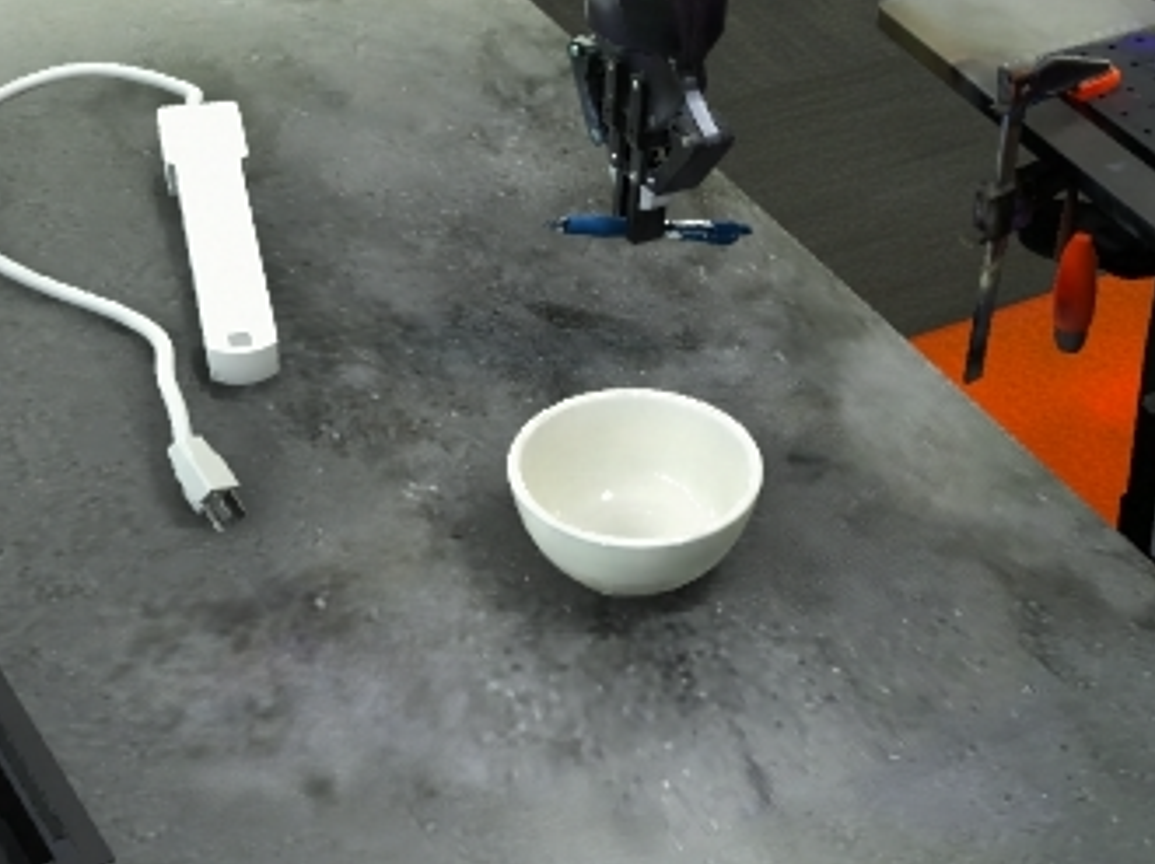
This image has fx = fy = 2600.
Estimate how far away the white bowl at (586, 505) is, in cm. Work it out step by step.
Physical span ~ 13.0 cm
Edges: (515, 439), (738, 535)
Span in pixels = sqrt((738 - 515)**2 + (535 - 439)**2) = 243 px
Distance from the camera = focal length * physical span / span in pixels = 2600 * 13.0 / 243 = 139.1 cm
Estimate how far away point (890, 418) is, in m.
1.499
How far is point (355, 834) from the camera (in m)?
1.207
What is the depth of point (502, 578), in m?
1.360
